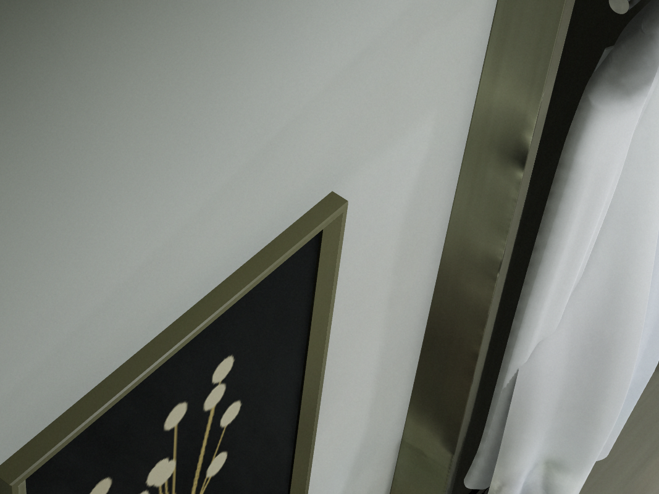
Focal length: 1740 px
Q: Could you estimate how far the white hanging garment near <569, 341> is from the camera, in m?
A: 2.02 m.
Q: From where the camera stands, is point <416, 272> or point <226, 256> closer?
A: Point <226, 256>.
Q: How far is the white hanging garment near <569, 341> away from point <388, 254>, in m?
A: 0.31 m.
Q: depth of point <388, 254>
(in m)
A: 1.81 m.
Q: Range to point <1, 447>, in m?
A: 1.36 m.
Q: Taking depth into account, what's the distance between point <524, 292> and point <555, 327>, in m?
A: 0.07 m.
